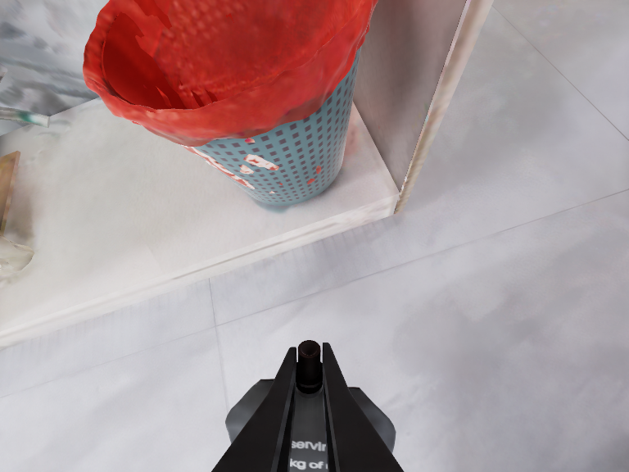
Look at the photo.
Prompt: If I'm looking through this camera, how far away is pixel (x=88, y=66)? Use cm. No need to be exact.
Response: 22 cm.

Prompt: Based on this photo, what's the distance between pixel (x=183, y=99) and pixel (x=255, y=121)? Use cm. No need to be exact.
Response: 22 cm.

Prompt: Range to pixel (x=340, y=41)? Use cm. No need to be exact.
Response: 18 cm.

